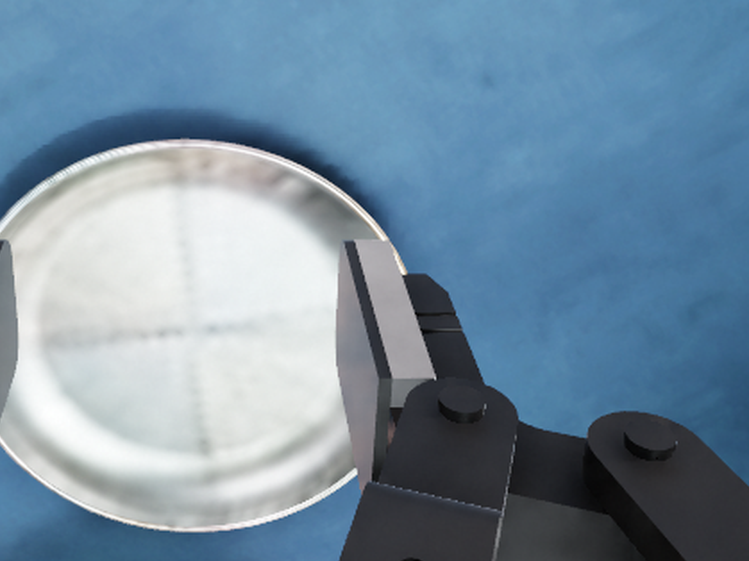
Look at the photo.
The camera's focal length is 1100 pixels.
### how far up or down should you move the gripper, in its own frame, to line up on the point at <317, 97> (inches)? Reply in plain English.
The up/down offset of the point at <317, 97> from the tool axis, in the end effector's frame, is 1.0 inches down.

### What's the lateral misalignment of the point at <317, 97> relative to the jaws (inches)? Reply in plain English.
The horizontal offset in the image from the tool tip to the point at <317, 97> is 1.4 inches right.

